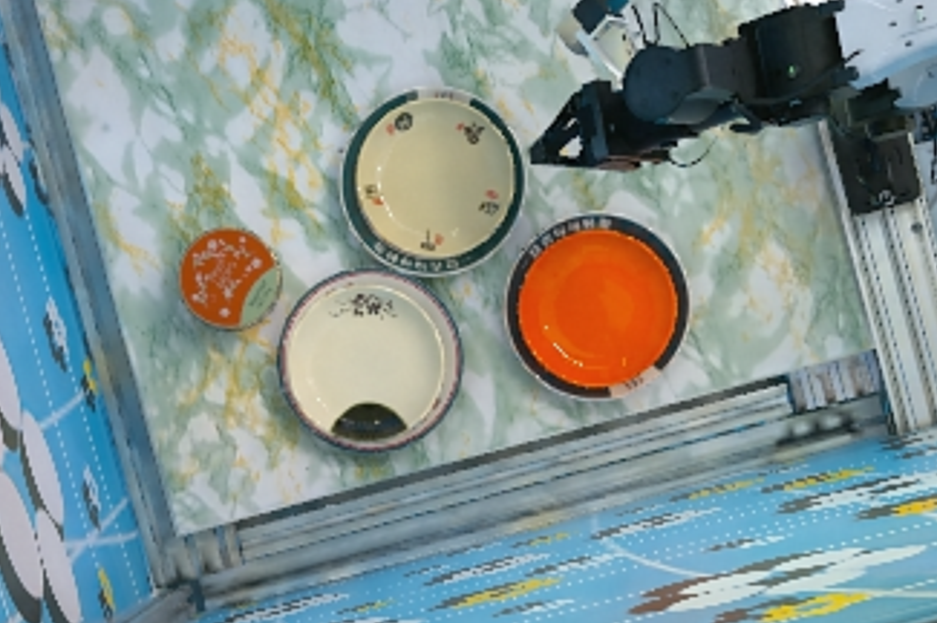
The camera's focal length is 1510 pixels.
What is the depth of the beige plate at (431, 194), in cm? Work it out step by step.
True size ≈ 15.2 cm
Edges: (357, 177), (516, 177)
Size in the image = 516 − 357 = 159 px
Depth = focal length × true size ÷ size in the image = 1510 × 15.2 ÷ 159 = 144.4 cm
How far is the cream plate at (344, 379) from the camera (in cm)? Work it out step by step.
True size ≈ 15.1 cm
Edges: (366, 286), (366, 443)
Size in the image = 443 − 286 = 157 px
Depth = focal length × true size ÷ size in the image = 1510 × 15.1 ÷ 157 = 145.2 cm
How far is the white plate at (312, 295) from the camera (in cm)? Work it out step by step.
True size ≈ 18.0 cm
Edges: (276, 361), (464, 361)
Size in the image = 464 − 276 = 188 px
Depth = focal length × true size ÷ size in the image = 1510 × 18.0 ÷ 188 = 144.6 cm
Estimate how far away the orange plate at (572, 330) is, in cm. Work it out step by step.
True size ≈ 15.2 cm
Edges: (518, 308), (677, 308)
Size in the image = 677 − 518 = 159 px
Depth = focal length × true size ÷ size in the image = 1510 × 15.2 ÷ 159 = 144.4 cm
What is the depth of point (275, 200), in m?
1.465
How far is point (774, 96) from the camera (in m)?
1.169
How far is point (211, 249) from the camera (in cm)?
142.6
